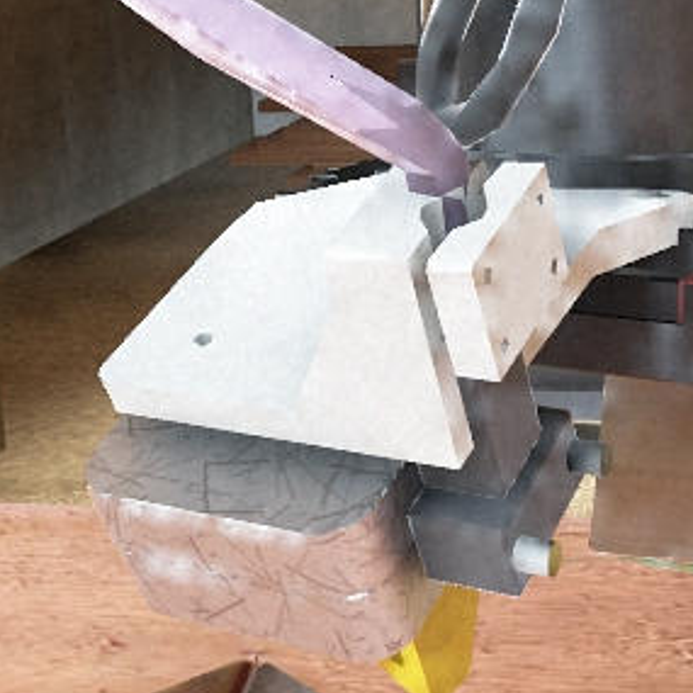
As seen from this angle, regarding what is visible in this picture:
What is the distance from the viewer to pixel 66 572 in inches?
18.84

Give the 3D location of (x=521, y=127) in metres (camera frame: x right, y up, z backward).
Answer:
(0.026, 0.032, -0.222)

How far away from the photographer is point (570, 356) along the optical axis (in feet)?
0.722

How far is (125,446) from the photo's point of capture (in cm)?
19.3

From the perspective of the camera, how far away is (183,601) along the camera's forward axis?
19.4 centimetres

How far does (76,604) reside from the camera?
1.499 ft

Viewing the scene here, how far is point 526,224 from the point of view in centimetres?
15.8

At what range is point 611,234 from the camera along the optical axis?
19.3 centimetres

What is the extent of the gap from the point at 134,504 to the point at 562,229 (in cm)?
6.3

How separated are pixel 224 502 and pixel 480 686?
0.231 meters

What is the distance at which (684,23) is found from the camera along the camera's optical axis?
0.704 ft

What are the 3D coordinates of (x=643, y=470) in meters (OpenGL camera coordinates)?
(0.063, -0.026, -0.319)

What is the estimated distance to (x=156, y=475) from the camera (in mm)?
186

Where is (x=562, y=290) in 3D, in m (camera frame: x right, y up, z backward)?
(0.026, 0.007, -0.184)
